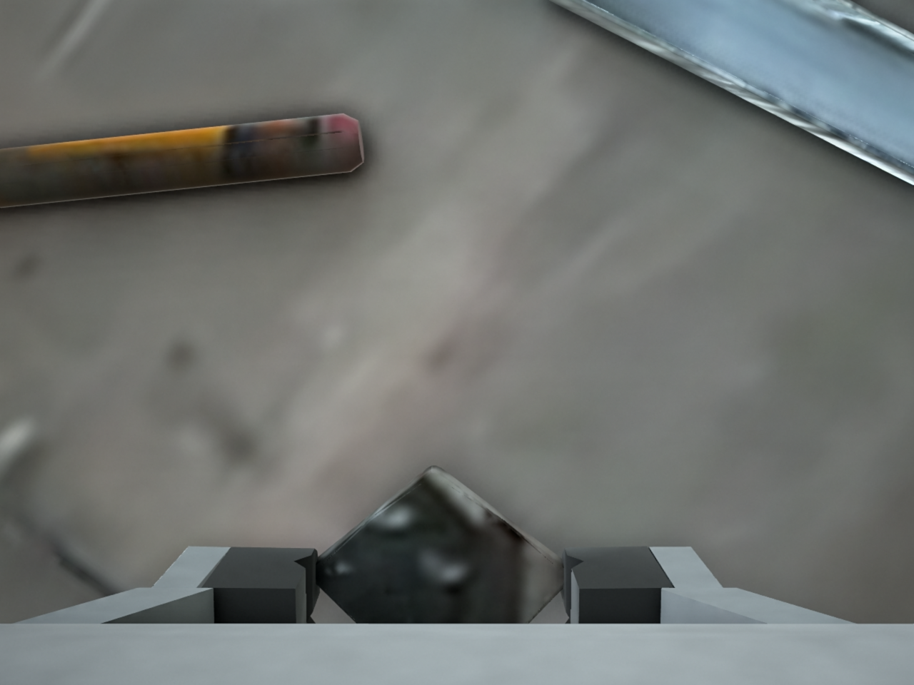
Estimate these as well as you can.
Question: How much approach distance remains between the fingertips and the yellow pencil?
Answer: 2.8 centimetres

Question: With depth held fixed, what translation aligns the gripper with the yellow pencil?
Answer: left 4.7 centimetres and up 5.2 centimetres

